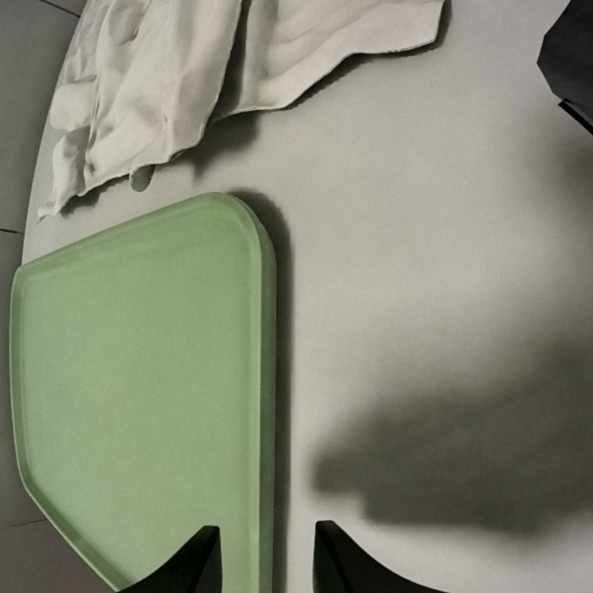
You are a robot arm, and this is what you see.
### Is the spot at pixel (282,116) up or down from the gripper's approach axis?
up

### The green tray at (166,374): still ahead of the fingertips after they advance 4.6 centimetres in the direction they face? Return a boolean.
true

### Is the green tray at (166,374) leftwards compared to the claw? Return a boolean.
true

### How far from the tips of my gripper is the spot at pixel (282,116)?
16.6 centimetres

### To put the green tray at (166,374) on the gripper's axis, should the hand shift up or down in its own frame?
up

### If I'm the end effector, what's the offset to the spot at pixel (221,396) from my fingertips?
2.0 centimetres left, 3.8 centimetres up, 5.5 centimetres forward

